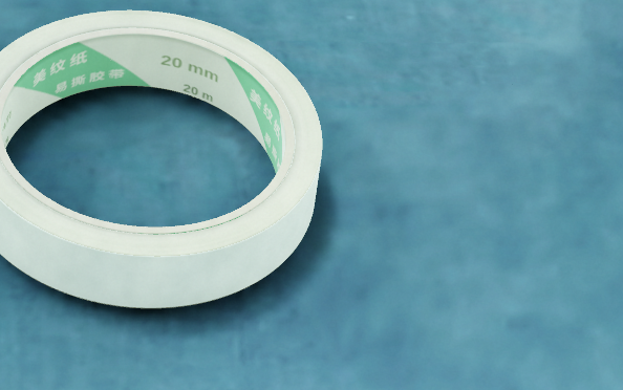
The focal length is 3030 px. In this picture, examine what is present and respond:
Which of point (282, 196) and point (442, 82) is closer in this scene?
point (282, 196)

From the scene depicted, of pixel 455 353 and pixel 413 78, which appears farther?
pixel 413 78

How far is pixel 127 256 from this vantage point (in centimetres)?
78.6

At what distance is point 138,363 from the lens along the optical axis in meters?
0.786

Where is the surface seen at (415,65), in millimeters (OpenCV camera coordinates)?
(30, -38, 882)

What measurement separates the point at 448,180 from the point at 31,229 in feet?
0.412

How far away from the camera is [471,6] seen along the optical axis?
904 millimetres

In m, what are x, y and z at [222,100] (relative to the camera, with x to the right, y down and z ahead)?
(-0.025, -0.027, 0.857)

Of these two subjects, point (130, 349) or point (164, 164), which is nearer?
point (130, 349)

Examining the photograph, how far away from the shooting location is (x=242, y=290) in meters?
0.809

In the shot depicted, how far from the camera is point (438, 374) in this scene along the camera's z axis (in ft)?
2.605

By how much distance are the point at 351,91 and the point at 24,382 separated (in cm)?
14.9

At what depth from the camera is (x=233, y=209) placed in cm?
83.1

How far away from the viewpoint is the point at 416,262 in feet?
2.701

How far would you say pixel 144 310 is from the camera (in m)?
0.800

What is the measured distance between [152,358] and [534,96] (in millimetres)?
156

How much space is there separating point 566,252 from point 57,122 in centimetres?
14.7
